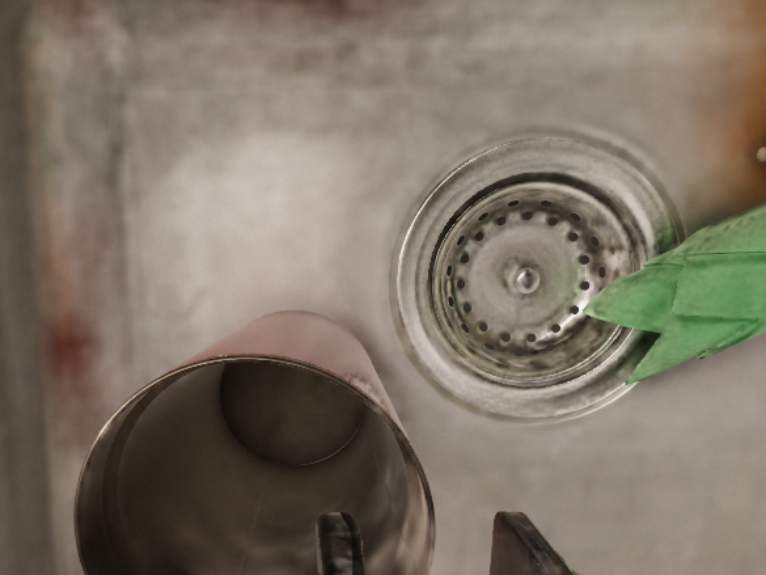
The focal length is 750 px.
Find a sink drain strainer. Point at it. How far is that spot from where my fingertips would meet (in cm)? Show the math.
Where the fingertips would meet: at (419, 549), depth ≈ 17.2 cm
Sink drain strainer: at (519, 329), depth ≈ 33.3 cm
Ahead = object depth - fingertip depth = 33.3 - 17.2 = 16.1 cm
Right of the fingertips ≈ 6.8 cm
Down from the fingertips ≈ -6.3 cm
Total distance = sqrt(ahead^2 + right^2 + down^2) = sqrt(16.1^2 + 6.8^2 + (-6.3)^2) = 18.6 cm
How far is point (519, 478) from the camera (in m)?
0.32
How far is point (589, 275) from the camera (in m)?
0.32
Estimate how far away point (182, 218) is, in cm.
30.3
